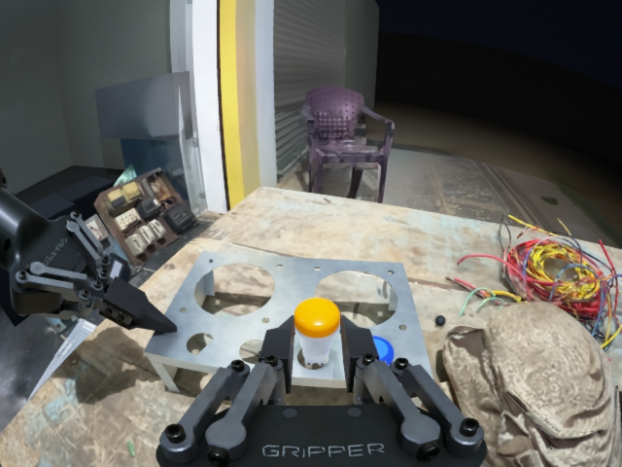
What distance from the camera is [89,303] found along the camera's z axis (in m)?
0.16

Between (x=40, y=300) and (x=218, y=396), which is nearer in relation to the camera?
(x=218, y=396)

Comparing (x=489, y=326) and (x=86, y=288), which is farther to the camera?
(x=489, y=326)

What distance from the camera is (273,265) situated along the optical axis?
0.925ft

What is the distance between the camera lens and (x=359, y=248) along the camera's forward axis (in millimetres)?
422

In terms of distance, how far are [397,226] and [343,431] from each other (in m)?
0.43

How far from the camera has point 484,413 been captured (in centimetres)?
18.2

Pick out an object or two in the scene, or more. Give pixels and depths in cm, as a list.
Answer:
- orange capped indicator lamp (325, 320): 16.3 cm

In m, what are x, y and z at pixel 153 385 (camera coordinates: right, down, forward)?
(-0.142, 0.137, 0.220)

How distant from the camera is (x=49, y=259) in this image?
14.7 cm

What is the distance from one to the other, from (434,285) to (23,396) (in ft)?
4.96

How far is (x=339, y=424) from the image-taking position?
0.08 m

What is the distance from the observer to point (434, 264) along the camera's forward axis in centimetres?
39.1

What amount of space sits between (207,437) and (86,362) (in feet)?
0.89

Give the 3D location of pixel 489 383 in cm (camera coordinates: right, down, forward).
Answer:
(14.6, 12.3, 19.4)

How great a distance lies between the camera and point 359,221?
0.49 m

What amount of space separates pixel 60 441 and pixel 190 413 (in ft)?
0.77
